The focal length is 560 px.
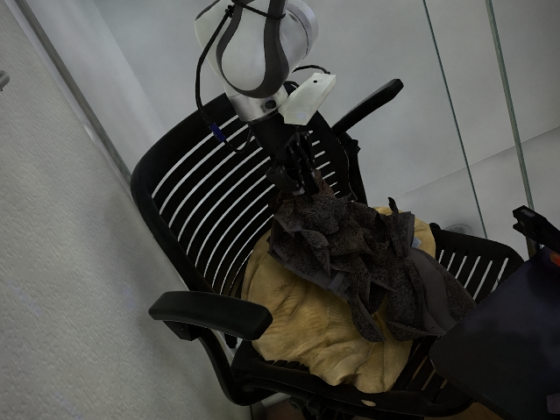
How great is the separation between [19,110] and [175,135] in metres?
0.263

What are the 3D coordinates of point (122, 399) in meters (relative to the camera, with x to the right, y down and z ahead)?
(-0.227, 0.272, 0.806)

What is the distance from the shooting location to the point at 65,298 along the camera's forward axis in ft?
2.529

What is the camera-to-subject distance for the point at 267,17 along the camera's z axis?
0.683 metres

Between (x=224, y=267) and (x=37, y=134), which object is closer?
(x=37, y=134)

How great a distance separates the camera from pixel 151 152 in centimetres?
98.0

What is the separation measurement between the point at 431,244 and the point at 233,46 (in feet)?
1.833

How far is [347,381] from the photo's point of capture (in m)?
0.905

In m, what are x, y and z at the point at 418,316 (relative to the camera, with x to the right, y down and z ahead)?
(0.218, 0.168, 0.882)

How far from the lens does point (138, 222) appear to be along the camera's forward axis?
1.232 meters

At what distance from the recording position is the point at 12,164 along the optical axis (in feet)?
2.587

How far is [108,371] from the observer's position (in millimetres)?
802

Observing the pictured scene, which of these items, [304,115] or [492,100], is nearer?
[304,115]

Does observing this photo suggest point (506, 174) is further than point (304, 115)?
Yes

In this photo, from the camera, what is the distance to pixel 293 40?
2.455ft

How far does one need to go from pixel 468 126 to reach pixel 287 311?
141.7 centimetres

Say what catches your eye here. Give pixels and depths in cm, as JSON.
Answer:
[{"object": "black chair", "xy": [232, 318], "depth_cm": 78.1}, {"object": "grey brown towel", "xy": [418, 284], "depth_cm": 89.6}]

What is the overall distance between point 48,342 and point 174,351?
44.1cm
